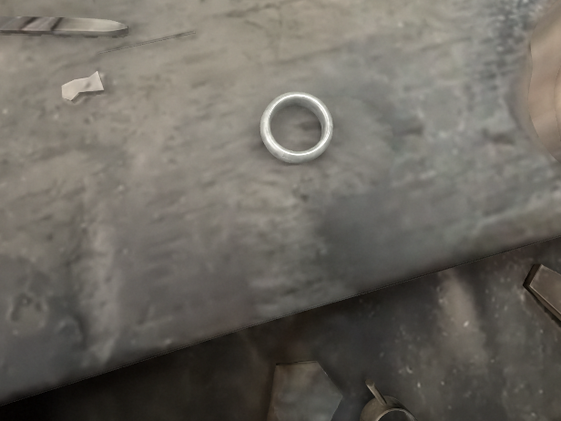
Operator: Range to the long flat brown bar at (560, 297), in inches? Return JSON.
Robot: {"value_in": 8.4}
Operator: Range to the flat grey-brown polygon at (293, 395), in inches? Return JSON.
Robot: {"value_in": 7.8}
Operator: Range to the small off-white flake at (95, 86), in inches? Return JSON.
Robot: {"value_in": 4.2}
Operator: Range to the surface at (179, 387), in inches? Return JSON.
Robot: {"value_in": 7.8}
Operator: Range to the surface at (376, 401), in inches? Return JSON.
Robot: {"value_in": 7.9}
Operator: Range to the surface at (321, 367), in inches? Return JSON.
Robot: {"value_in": 8.0}
